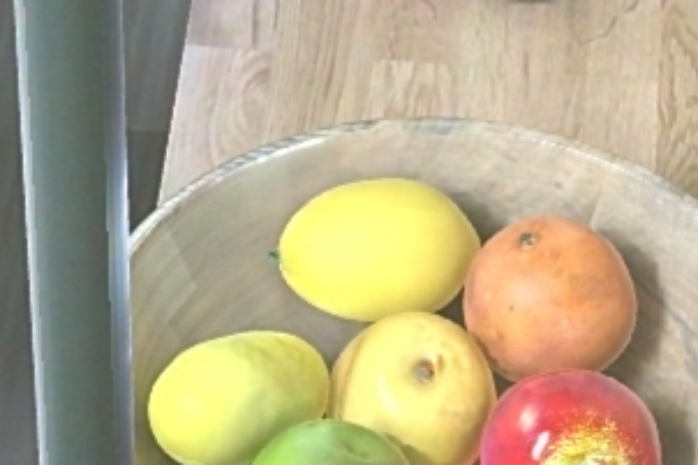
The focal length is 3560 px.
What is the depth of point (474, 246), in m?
1.63
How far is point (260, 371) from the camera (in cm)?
154.3
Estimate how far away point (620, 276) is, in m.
1.61
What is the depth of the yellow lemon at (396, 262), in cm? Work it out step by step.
True size: about 7.8 cm
Endpoints: (309, 203), (452, 299)
Size in the image = sqrt((452 - 309)^2 + (299 - 203)^2) = 172 px
Distance = focal length * true size / size in the image = 3560 * 7.8 / 172 = 161.4 cm
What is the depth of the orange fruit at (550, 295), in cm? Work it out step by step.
True size: about 7.6 cm
Endpoints: (464, 306), (633, 286)
Size in the image = sqrt((633 - 464)^2 + (306 - 286)^2) = 170 px
Distance = focal length * true size / size in the image = 3560 * 7.6 / 170 = 159.2 cm
